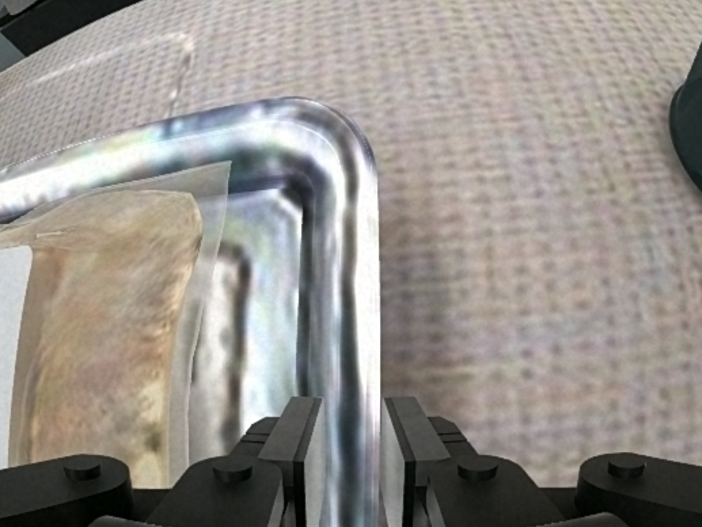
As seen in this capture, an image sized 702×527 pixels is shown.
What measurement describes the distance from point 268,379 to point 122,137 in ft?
0.314

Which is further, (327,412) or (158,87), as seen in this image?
(158,87)

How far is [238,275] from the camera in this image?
122 millimetres

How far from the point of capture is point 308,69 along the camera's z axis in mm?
214

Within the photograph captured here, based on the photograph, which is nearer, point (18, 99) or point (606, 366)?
point (606, 366)

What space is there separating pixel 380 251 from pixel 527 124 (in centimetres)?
8.9

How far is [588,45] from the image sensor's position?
18.5 cm

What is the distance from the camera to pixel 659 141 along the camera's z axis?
0.527ft

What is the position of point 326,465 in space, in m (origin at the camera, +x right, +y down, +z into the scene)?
(-0.006, 0.047, 0.093)

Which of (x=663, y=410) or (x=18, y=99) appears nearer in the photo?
(x=663, y=410)

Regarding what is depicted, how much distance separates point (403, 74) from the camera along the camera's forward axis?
20.0 cm

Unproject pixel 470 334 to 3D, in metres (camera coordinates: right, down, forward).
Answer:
(0.044, 0.026, 0.155)

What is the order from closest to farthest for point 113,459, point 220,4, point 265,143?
point 113,459
point 265,143
point 220,4

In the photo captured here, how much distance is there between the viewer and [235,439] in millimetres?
107

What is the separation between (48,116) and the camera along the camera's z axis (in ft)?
0.872

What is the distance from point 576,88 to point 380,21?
11.3 cm

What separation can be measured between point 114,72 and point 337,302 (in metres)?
0.273

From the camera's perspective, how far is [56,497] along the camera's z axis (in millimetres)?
34

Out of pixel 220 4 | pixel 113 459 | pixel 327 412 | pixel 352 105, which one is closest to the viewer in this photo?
pixel 113 459

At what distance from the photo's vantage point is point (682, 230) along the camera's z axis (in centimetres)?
14.7

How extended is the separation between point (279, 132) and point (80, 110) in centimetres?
22.9

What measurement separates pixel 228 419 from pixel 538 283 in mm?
119

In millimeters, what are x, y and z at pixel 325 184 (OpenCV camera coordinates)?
(-7, -22, 120)
